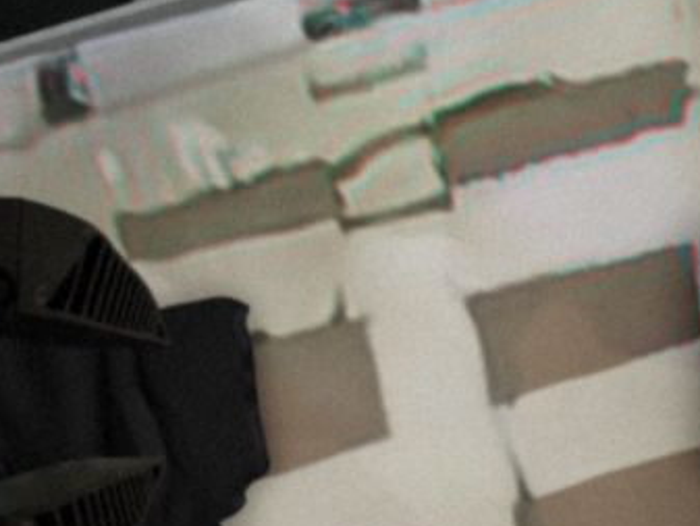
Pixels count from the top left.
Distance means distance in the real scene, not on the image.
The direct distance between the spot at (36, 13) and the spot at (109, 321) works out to twenty-two inches.
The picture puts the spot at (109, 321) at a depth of six inches.
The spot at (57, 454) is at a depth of eleven inches.
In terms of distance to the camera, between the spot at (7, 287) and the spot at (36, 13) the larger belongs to the spot at (36, 13).
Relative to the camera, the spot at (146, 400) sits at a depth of ten inches.
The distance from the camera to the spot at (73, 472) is six inches.
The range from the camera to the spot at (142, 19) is fourteen inches.
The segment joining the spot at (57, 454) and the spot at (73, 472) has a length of five inches.
